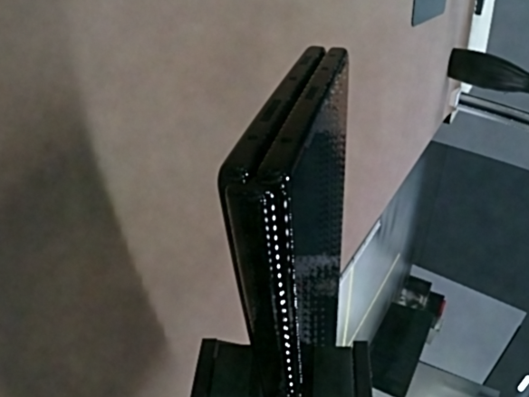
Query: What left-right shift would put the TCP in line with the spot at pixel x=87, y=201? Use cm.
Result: 8.1 centimeters left
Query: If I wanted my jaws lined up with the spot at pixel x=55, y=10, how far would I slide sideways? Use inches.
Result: 3.0 inches left
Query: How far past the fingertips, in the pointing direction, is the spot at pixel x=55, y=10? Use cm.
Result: 6.2 centimeters
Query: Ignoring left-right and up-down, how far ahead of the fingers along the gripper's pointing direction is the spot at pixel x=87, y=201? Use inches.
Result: 2.1 inches
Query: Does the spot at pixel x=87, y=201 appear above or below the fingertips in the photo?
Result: above
